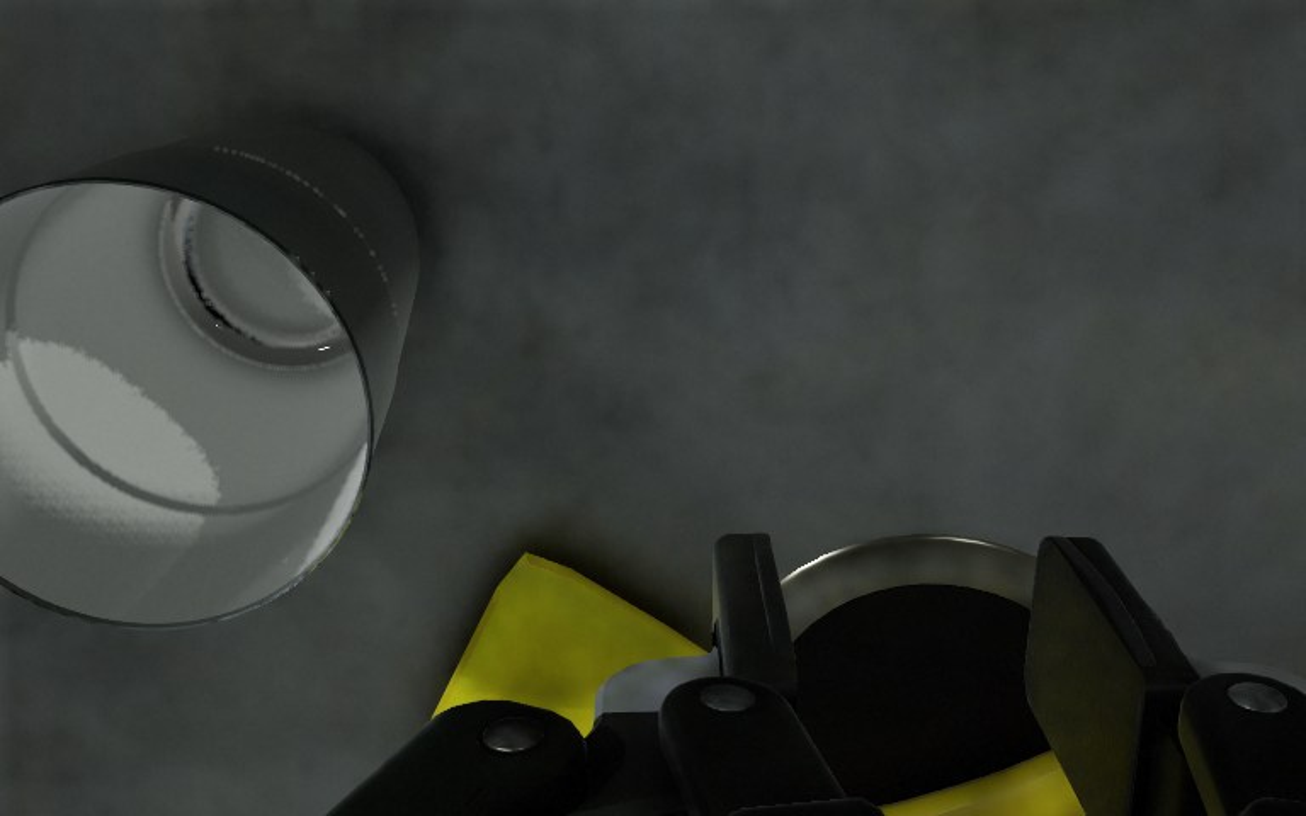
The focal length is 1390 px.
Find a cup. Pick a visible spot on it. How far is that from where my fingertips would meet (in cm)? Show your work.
Where the fingertips would meet: at (888, 602), depth ≈ 16.8 cm
Cup: at (288, 293), depth ≈ 29.0 cm
Ahead = object depth - fingertip depth = 29.0 - 16.8 = 12.2 cm
Right of the fingertips ≈ -10.4 cm
Down from the fingertips ≈ -4.7 cm
Distance = √(ahead² + right² + down²) = √(12.2² + (-10.4)² + (-4.7)²) = 16.7 cm
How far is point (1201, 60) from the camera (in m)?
0.277
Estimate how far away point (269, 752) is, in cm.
32.9
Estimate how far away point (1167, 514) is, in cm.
31.0
